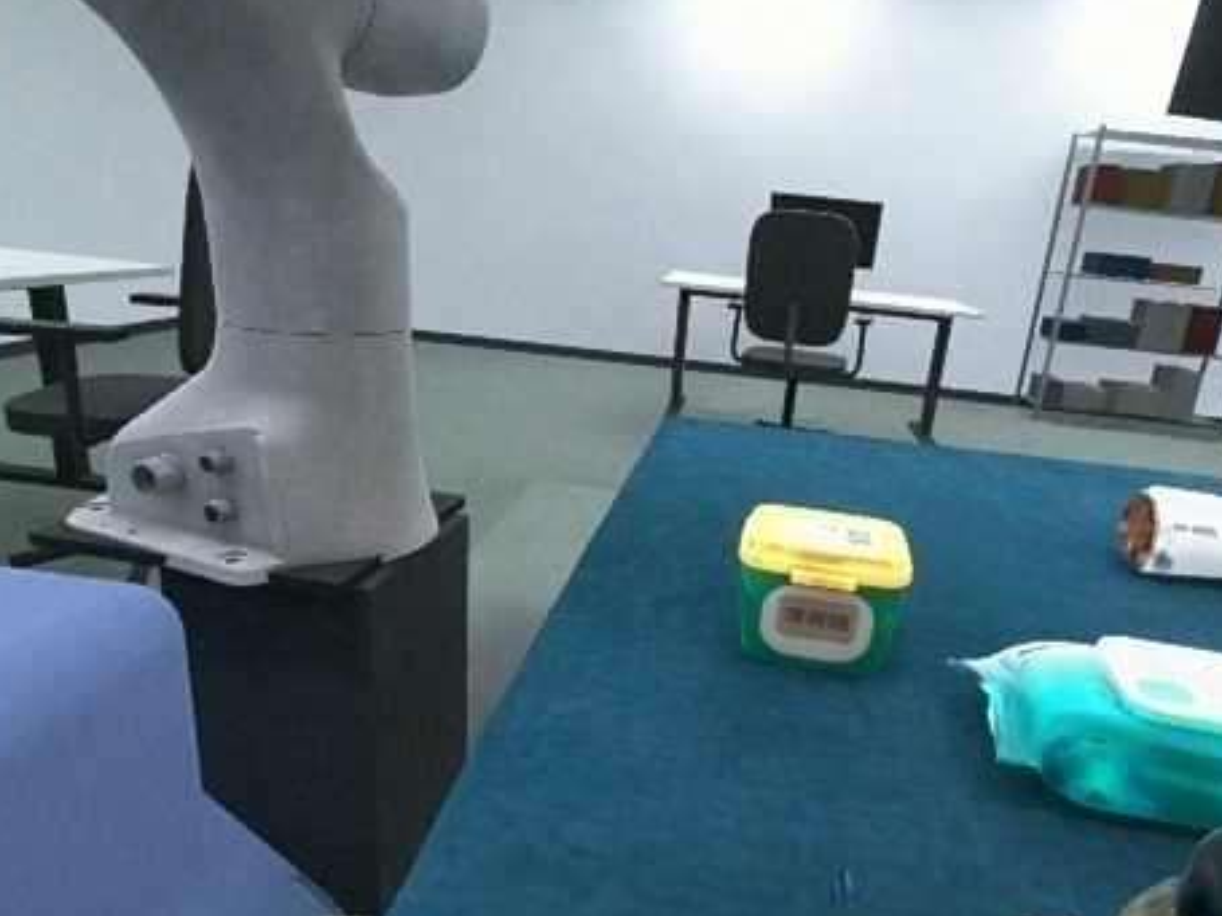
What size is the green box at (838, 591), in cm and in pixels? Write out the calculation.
True size ≈ 8.3 cm
Edge pixels: (741, 578), (902, 601)
Apparent size = √((902 − 741)² + (601 − 578)²) = 163 px
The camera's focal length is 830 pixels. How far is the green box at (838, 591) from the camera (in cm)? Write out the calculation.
Distance from the camera = focal length × true size ÷ apparent size = 830 × 8.3 ÷ 163 = 42.3 cm
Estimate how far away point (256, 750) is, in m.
0.543
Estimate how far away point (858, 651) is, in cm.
43.7
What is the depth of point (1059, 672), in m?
0.386
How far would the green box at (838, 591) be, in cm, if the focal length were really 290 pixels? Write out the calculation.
Distance from the camera = focal length × true size ÷ apparent size = 290 × 8.3 ÷ 163 = 14.8 cm
